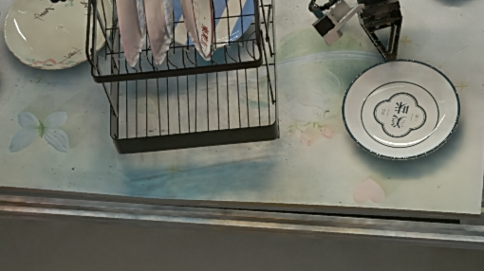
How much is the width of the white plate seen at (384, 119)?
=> Around 0.20 m, I'd say.
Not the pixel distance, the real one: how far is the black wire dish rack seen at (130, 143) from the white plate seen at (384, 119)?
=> Somewhere around 0.43 m.
